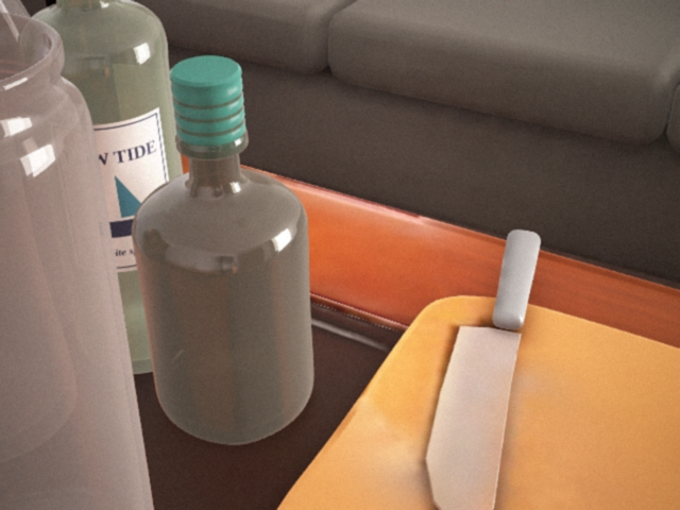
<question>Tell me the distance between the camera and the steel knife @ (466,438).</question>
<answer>506 mm</answer>
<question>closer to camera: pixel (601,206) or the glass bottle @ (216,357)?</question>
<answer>the glass bottle @ (216,357)</answer>
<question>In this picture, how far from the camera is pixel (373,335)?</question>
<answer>616 mm</answer>
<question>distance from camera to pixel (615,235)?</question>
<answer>1803 mm</answer>
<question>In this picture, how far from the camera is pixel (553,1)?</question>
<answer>1911 mm</answer>
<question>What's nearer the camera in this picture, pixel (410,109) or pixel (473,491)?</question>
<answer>pixel (473,491)</answer>
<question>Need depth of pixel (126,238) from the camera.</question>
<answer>530 mm</answer>
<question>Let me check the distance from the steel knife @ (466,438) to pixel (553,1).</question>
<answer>1569 mm</answer>
